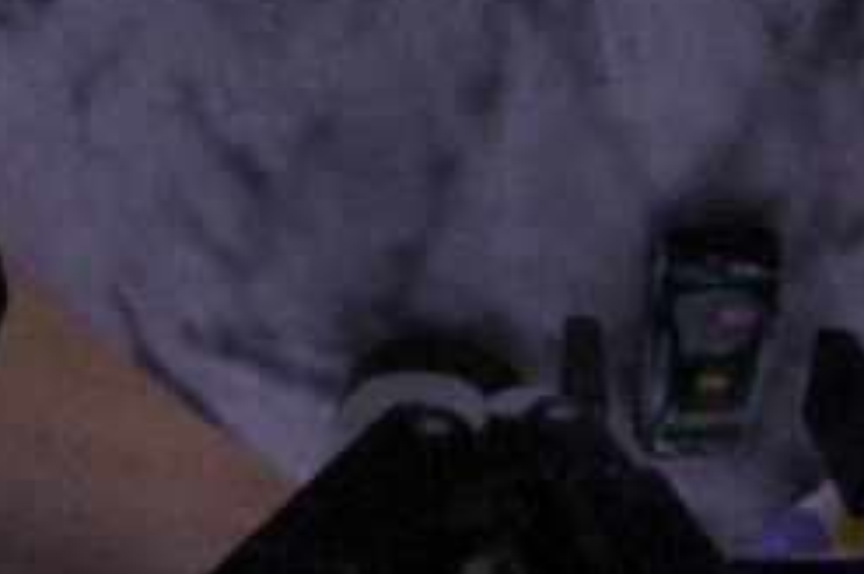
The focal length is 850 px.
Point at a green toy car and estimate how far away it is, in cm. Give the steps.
Position in the image: (729, 330)
Opposite edges: (647, 336), (768, 349)
Span in pixels = sqrt((768 - 647)^2 + (349 - 336)^2) = 122 px
Actual span: about 2.5 cm
Distance from the camera = focal length * actual span / span in pixels = 850 * 2.5 / 122 = 17.4 cm
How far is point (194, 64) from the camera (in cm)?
15.3
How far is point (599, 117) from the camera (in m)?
0.156
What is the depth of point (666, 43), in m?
0.146
